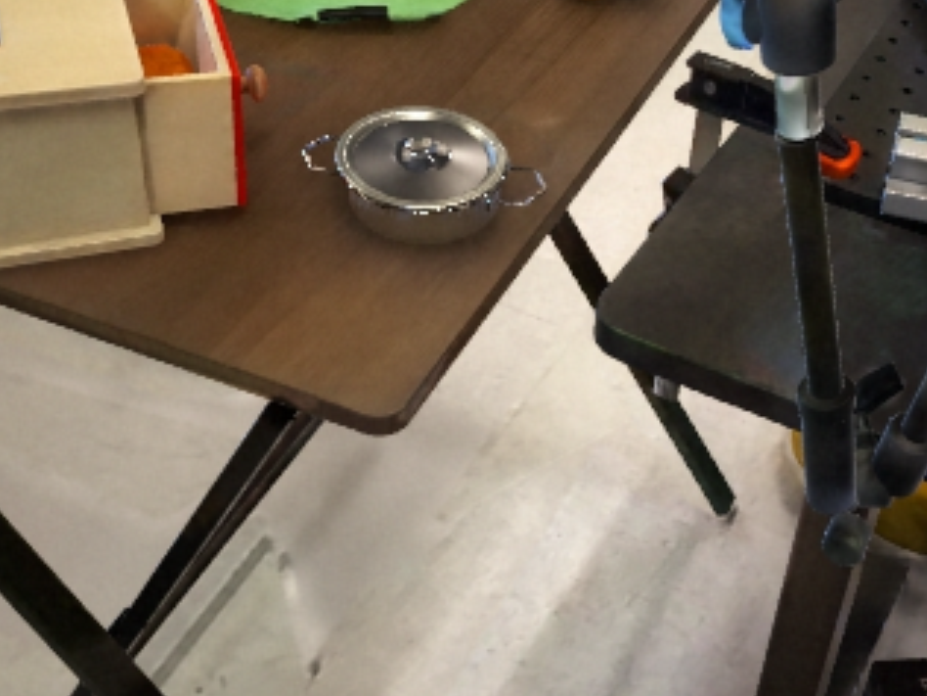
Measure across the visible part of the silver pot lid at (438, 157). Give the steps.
Actual size ≈ 9.8 cm
Endpoints: (335, 157), (504, 157)
Apparent size = 504 − 335 = 169 px
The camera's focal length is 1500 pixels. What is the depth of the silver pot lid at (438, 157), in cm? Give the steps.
Distance from the camera = focal length × actual size ÷ apparent size = 1500 × 9.8 ÷ 169 = 87.0 cm
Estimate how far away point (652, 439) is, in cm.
176.4
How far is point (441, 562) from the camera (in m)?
1.60
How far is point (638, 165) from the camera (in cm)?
217.3
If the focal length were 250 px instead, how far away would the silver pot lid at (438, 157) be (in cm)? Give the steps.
Distance from the camera = focal length × actual size ÷ apparent size = 250 × 9.8 ÷ 169 = 14.5 cm
